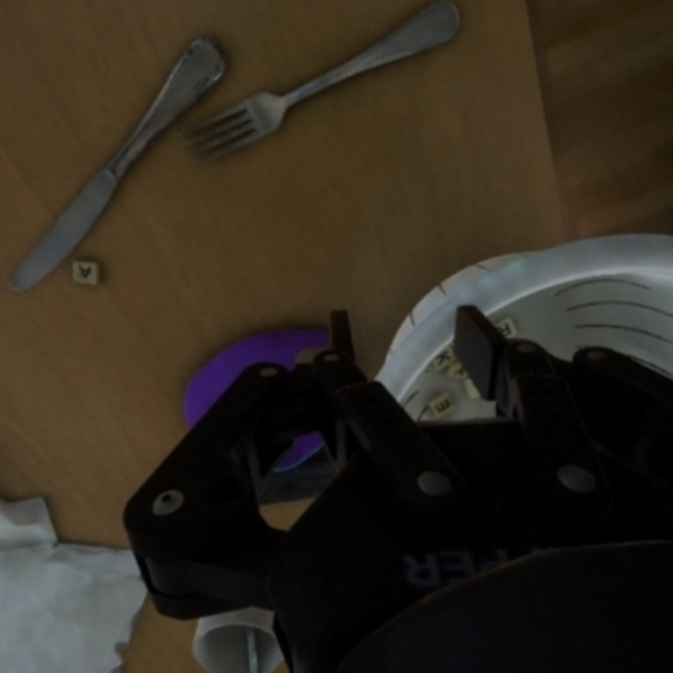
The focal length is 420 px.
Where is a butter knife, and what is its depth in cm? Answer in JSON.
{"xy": [57, 243], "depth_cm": 33.8}
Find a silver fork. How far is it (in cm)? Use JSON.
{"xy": [437, 25], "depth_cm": 28.9}
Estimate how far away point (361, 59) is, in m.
0.29
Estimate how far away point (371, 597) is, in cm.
6.3
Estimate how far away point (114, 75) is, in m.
0.30
